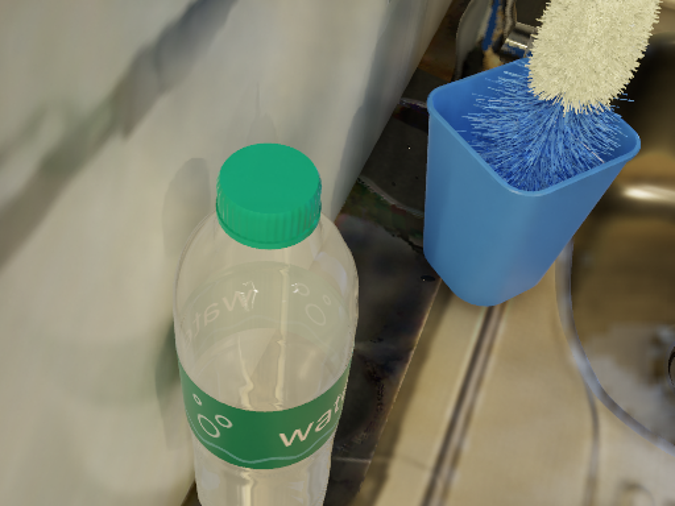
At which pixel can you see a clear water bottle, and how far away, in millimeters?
(249,373), 223 millimeters

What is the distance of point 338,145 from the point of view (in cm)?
41.0

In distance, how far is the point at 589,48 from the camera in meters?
0.327

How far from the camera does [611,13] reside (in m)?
0.319

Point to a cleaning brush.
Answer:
(570, 44)

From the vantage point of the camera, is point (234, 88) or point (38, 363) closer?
point (38, 363)

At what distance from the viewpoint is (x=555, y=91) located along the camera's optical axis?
344 mm

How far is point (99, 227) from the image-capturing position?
0.189 meters

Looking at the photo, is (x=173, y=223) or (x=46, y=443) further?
(x=173, y=223)

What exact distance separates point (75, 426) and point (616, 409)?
0.305 meters

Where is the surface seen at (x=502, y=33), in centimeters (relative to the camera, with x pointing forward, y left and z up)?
(48.5, -10.3, 13.7)

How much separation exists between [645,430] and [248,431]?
25.6cm

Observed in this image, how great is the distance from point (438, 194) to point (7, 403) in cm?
26.8

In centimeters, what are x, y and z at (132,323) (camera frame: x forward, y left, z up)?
(22.8, 6.0, -2.1)

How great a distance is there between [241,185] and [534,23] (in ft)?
1.606

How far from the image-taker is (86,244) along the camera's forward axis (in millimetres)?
186

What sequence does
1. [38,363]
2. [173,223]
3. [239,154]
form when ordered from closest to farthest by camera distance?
[38,363] → [239,154] → [173,223]

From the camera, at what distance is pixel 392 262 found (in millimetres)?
454

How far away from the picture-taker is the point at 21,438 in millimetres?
188
